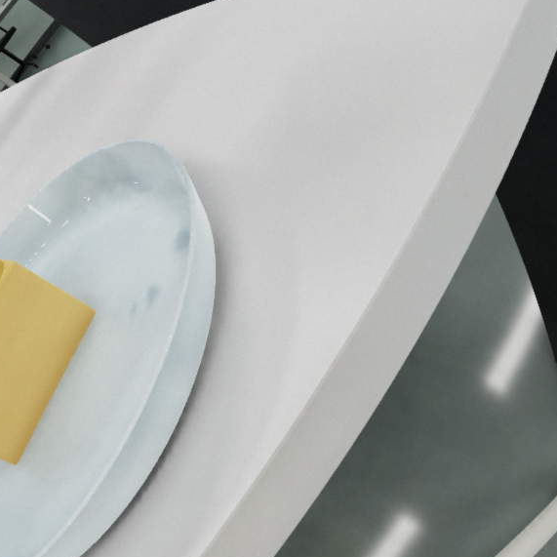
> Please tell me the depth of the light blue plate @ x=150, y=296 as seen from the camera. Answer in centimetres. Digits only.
16.7
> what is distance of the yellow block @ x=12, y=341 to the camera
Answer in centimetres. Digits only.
16.0
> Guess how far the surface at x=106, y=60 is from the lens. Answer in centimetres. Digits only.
37.4
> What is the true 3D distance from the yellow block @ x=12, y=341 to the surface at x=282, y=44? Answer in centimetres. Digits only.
15.7
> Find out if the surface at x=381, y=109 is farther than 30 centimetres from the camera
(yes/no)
no
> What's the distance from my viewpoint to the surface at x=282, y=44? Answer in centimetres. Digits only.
21.5
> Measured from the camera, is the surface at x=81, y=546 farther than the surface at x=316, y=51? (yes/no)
no
